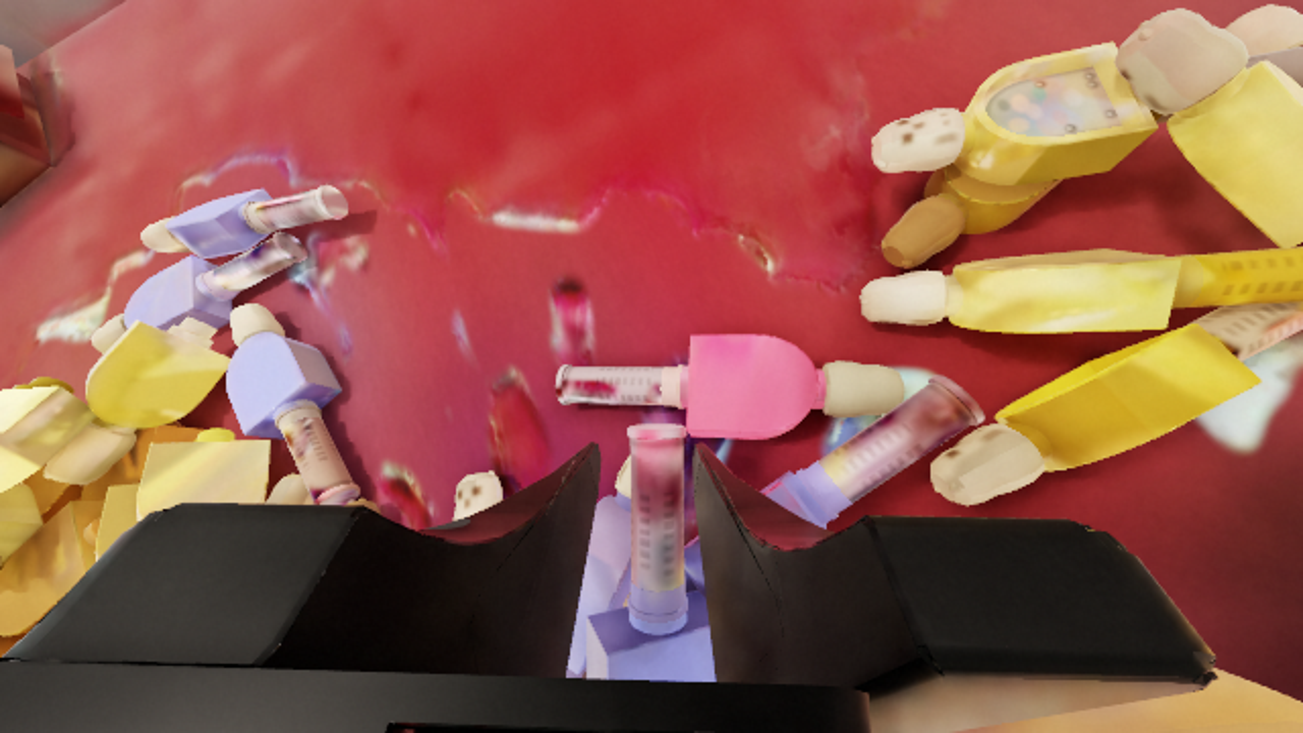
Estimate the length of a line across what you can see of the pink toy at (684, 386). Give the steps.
True size ≈ 17.1 cm
Edges: (556, 386), (903, 386)
Size in the image = 903 - 556 = 347 px
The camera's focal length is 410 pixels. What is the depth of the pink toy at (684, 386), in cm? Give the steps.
Depth = focal length × true size / size in the image = 410 × 17.1 / 347 = 20.2 cm
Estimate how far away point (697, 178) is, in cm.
27.2
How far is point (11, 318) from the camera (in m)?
0.382
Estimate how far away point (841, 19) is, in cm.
28.5
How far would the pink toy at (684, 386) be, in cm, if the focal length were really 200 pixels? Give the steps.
Depth = focal length × true size / size in the image = 200 × 17.1 / 347 = 9.9 cm
